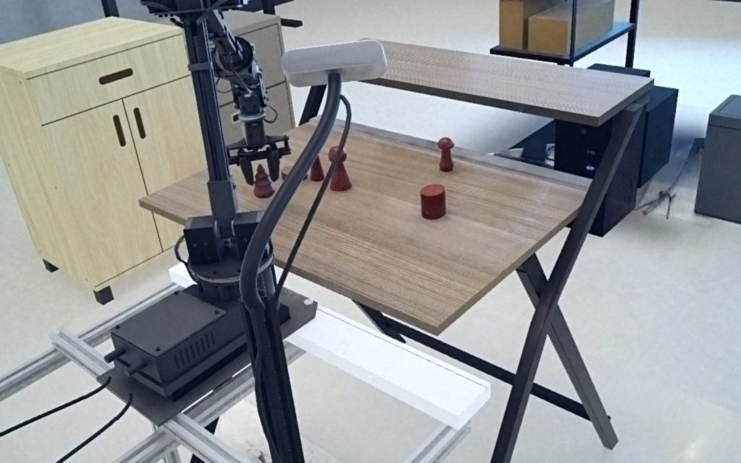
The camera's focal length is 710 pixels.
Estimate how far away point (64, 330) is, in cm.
90.5
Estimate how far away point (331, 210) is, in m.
1.113
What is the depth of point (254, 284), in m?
0.504
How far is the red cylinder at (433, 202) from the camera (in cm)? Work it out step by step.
Actual size ≈ 5.3 cm
Edge pixels: (432, 184), (434, 219)
Size in pixels = √((434 − 432)² + (219 − 184)²) = 35 px
Depth = focal length × actual size / size in pixels = 710 × 5.3 / 35 = 107.5 cm
